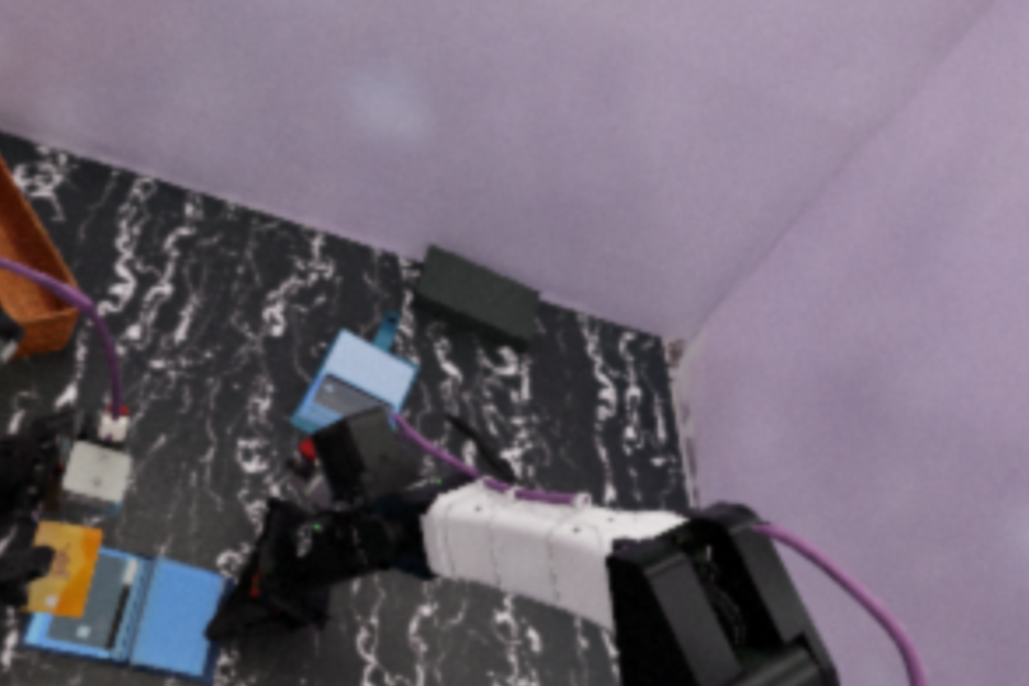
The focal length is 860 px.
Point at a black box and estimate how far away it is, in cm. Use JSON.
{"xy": [502, 299], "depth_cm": 111.0}
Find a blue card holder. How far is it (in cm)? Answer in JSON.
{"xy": [159, 645], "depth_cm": 72.8}
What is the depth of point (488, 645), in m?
0.850
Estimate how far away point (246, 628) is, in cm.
72.7
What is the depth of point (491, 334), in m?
1.087
